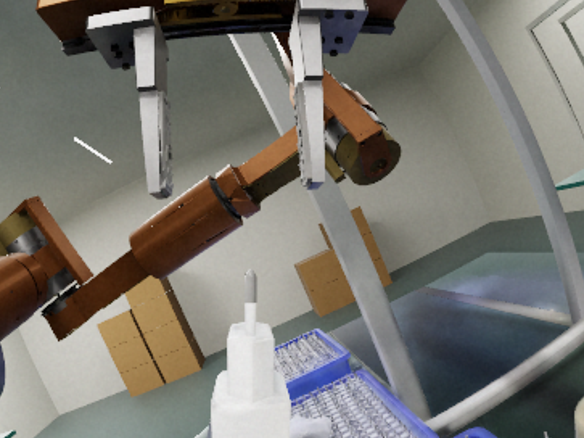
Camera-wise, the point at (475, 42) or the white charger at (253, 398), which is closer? The white charger at (253, 398).
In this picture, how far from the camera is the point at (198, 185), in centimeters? 43.3cm.
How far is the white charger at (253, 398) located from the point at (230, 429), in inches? 0.5in.
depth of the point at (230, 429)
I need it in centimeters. 10.9cm.
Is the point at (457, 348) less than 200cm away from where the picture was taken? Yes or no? Yes.
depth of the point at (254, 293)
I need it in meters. 0.123m.
